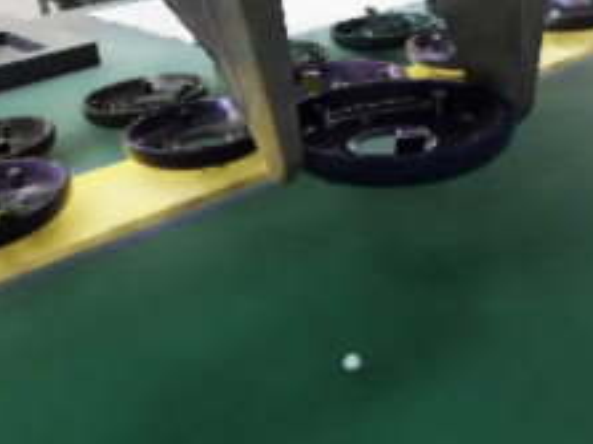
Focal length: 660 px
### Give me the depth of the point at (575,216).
~140 millimetres

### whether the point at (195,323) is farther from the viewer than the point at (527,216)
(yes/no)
No

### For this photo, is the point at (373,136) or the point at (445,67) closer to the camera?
The point at (373,136)

